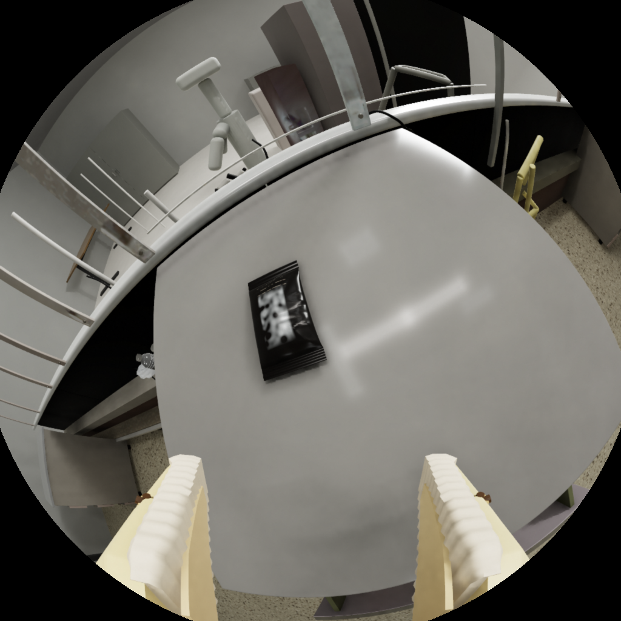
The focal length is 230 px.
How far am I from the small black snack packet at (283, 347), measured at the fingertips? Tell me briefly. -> Looks like 0.132 m.
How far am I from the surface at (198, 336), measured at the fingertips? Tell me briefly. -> Looks like 0.245 m.
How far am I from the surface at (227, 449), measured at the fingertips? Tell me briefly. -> Looks like 0.162 m.
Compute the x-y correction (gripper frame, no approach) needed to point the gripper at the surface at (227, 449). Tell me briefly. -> Move 0.092 m to the left and 0.060 m down.
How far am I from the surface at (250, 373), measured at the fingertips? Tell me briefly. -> Looks like 0.154 m.
